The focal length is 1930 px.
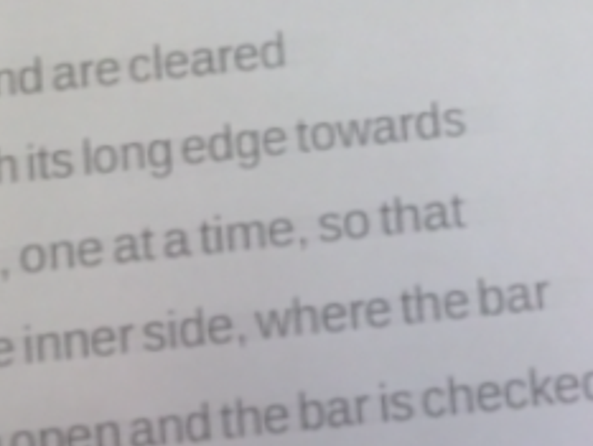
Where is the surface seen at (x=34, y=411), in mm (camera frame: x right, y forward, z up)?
(-18, 138, -13)

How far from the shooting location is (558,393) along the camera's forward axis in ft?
0.440

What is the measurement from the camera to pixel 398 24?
13.9 centimetres

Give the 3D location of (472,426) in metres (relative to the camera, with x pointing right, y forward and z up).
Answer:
(0.012, 0.134, -0.014)

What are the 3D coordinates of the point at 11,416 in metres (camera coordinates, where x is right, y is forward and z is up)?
(-0.020, 0.138, -0.013)

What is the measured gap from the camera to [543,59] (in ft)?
0.451

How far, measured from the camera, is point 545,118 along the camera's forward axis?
13.7cm

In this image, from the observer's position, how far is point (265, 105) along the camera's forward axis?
0.456 feet

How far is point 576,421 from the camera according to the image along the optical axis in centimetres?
13.4

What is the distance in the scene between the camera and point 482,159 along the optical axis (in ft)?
0.449

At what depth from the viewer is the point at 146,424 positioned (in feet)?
0.448

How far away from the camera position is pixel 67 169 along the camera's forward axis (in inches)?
5.50
